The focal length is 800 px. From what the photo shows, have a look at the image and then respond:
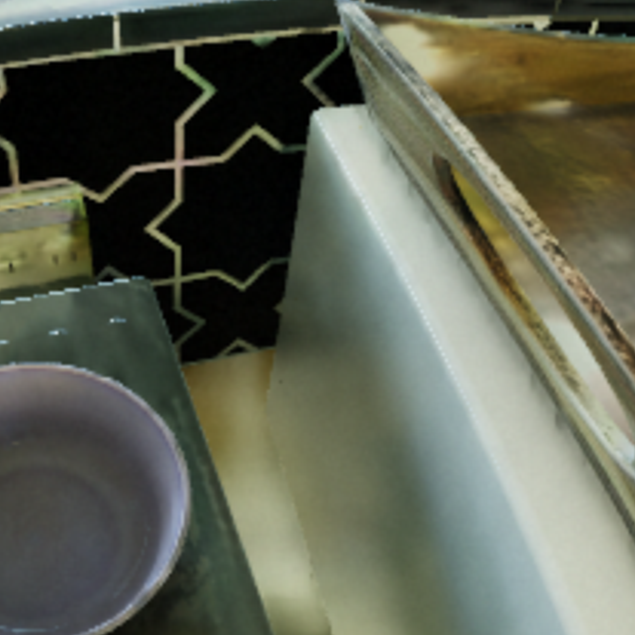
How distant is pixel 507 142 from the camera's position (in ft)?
1.341

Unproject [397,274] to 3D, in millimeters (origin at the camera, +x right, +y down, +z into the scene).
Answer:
(35, -18, 348)

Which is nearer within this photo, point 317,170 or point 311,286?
point 317,170

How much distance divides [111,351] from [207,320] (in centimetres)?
28.3

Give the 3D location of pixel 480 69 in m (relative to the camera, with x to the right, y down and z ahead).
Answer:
(0.091, -0.131, 0.409)

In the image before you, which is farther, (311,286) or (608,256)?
(311,286)

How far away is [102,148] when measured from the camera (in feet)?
1.567

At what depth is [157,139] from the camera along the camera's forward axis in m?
0.489

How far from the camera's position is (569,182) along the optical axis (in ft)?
1.291

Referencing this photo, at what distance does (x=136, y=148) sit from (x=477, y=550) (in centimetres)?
32.5

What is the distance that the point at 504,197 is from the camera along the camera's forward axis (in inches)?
10.72

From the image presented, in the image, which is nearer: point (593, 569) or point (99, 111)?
point (593, 569)

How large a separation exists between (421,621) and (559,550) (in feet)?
0.407

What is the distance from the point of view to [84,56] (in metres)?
0.424

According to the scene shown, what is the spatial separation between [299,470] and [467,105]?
10.64 inches

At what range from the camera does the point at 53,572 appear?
0.276m

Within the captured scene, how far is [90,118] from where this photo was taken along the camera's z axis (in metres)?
0.457
